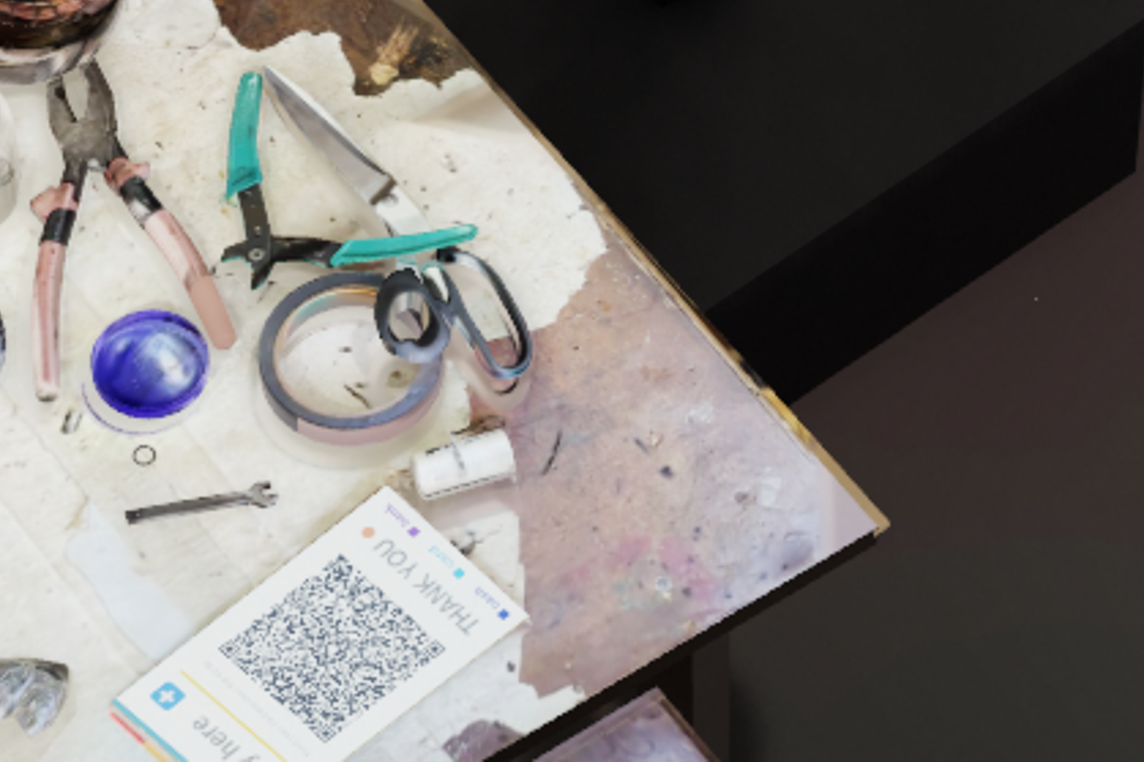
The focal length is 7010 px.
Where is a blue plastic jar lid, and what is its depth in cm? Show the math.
Position in the image: (129, 372)
Endpoints: (93, 375), (209, 352)
Apparent size = √((209 - 93)² + (375 - 352)²) = 118 px
Real size ≈ 7.5 cm
Depth = focal length · real size / apparent size = 7010 · 7.5 / 118 = 445.6 cm
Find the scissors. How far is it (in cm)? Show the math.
Position in the image: (443, 307)
Endpoints: (377, 294), (526, 323)
Apparent size = √((526 - 377)² + (323 - 294)²) = 152 px
Real size ≈ 9.8 cm
Depth = focal length · real size / apparent size = 7010 · 9.8 / 152 = 452.0 cm
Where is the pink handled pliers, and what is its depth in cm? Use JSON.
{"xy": [86, 135], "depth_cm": 449.6}
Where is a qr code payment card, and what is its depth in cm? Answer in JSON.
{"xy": [364, 635], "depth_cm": 429.5}
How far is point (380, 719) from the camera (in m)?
4.26
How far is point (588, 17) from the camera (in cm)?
523.0
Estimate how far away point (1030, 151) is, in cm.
525.4
